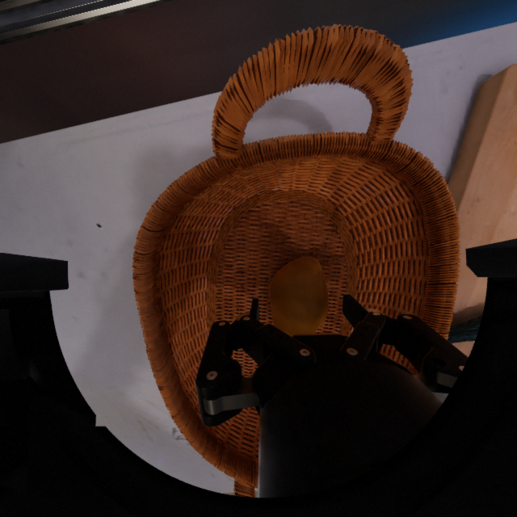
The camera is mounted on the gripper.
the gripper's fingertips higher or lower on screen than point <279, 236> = lower
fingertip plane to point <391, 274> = 10mm
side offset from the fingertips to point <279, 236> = left by 20mm
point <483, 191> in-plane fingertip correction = right by 180mm, up by 113mm
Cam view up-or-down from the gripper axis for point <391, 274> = up
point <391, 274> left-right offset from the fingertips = right by 101mm
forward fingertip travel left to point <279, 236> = 30mm
